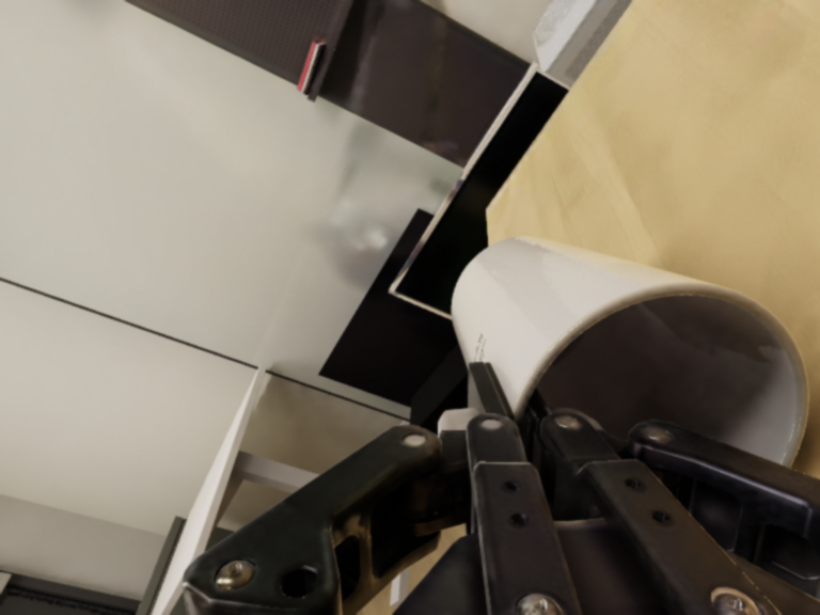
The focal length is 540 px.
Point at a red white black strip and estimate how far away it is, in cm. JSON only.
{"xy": [316, 48], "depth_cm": 127.4}
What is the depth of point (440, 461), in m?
0.118
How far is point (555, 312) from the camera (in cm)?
14.5
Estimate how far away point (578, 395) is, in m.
0.235
